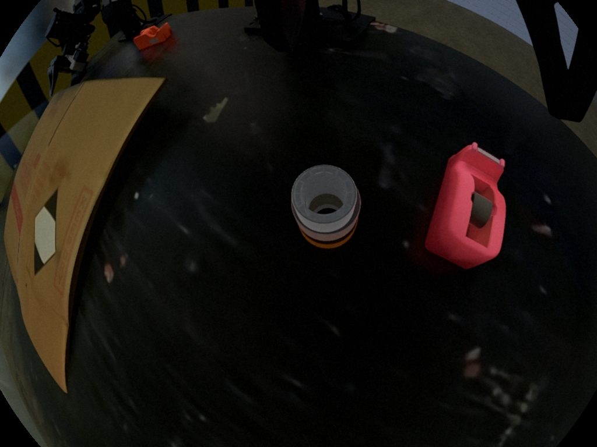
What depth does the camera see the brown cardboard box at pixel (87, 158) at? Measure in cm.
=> About 21.8 cm.
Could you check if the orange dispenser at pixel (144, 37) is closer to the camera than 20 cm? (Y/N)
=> N.
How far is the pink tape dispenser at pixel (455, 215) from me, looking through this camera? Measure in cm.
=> About 13.5 cm.
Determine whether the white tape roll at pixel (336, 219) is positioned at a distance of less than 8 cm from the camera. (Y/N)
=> N.
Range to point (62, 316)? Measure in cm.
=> About 18.3 cm.
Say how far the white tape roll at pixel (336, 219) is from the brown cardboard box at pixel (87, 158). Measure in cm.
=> About 33.0 cm.
